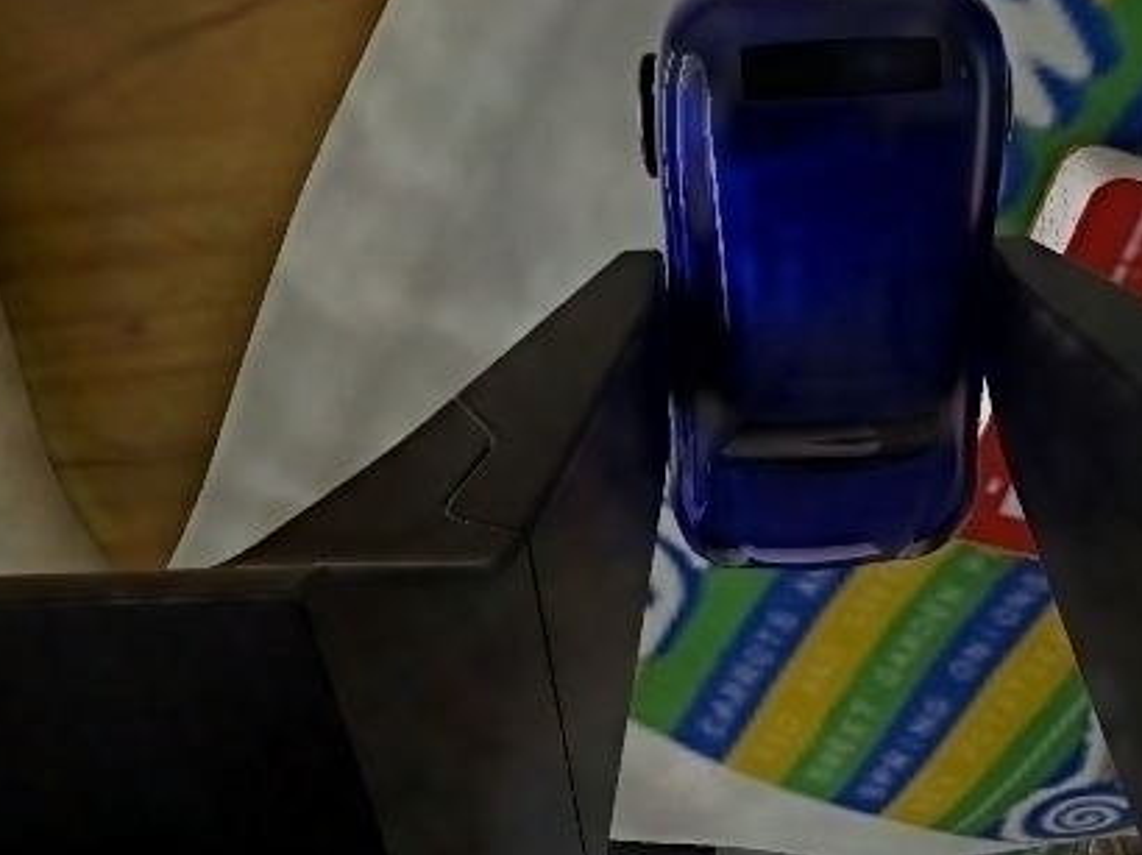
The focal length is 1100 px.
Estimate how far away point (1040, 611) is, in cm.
22.4
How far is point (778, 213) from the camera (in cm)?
8.8
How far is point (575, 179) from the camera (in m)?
0.177
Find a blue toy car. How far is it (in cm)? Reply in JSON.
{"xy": [778, 146], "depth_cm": 8.6}
